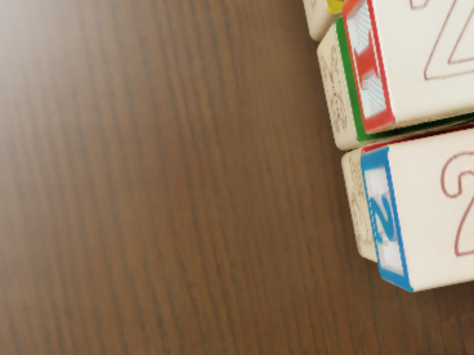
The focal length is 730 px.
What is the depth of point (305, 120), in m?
0.20
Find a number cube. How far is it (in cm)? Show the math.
Location: (442, 219)
Edge pixels: (445, 134), (473, 280)
Size in the image = √((473 − 445)² + (280 − 134)²) = 149 px
Actual size ≈ 3.0 cm
Depth = focal length × actual size / size in the image = 730 × 3.0 / 149 = 14.7 cm
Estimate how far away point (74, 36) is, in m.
0.20
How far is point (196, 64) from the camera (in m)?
0.20
